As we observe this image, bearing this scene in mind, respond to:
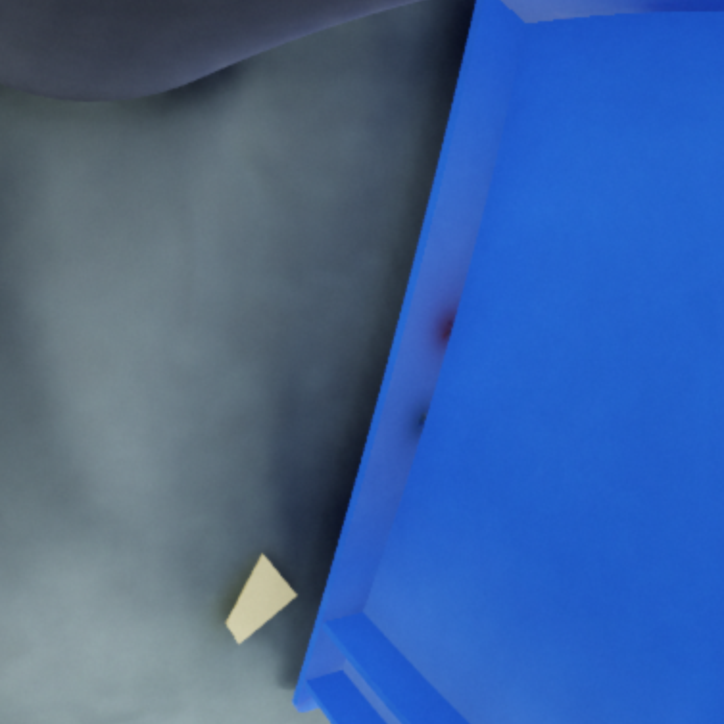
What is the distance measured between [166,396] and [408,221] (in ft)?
0.26

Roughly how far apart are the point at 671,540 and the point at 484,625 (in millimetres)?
59

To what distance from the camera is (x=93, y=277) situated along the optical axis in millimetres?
99

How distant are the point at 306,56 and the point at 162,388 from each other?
8.5 centimetres

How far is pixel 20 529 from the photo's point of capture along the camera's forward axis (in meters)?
0.10

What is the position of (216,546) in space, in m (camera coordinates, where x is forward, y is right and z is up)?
(0.140, -0.041, -0.052)

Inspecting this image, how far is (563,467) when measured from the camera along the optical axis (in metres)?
0.12

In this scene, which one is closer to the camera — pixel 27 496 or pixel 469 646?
pixel 27 496

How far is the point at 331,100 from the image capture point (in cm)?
11.9

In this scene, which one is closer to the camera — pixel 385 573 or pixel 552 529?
pixel 552 529

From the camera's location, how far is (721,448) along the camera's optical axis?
0.09 m

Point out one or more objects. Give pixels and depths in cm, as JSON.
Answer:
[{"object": "yellow paper scrap", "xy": [269, 598], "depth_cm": 15.5}]

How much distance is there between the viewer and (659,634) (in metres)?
0.09

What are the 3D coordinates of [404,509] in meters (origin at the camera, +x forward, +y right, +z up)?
(0.162, 0.013, -0.046)

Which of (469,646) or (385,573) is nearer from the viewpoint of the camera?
(469,646)

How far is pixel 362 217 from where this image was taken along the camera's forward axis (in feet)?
0.45

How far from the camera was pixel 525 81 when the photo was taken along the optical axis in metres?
0.13

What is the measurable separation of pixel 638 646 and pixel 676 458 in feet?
0.14
